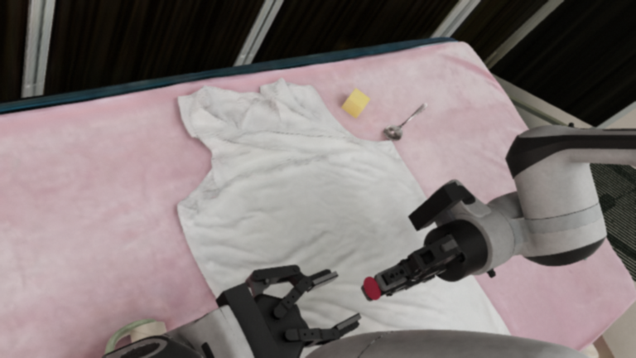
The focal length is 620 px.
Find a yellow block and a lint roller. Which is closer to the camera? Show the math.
Yellow block: at (358, 103), depth: about 115.0 cm
Lint roller: at (126, 330), depth: about 76.9 cm
Compare the depths: 76.9 < 115.0
Answer: lint roller
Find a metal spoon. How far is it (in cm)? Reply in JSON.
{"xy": [387, 133], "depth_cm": 118.6}
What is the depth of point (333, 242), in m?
1.004
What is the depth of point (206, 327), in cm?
56.4
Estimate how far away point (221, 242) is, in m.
0.922
